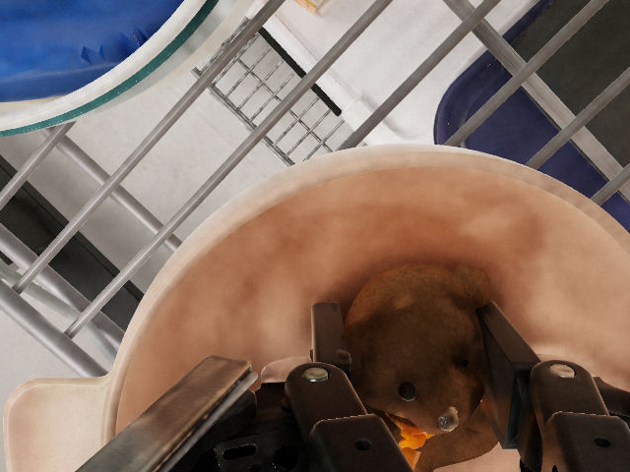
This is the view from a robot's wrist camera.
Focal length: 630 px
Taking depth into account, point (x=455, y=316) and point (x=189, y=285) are 0.06 m apart.
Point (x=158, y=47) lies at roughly 0.11 m from the camera.
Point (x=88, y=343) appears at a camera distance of 0.99 m.
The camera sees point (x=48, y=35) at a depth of 0.12 m.
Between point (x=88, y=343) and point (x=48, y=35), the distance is 0.95 m.
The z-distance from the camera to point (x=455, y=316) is 0.15 m.
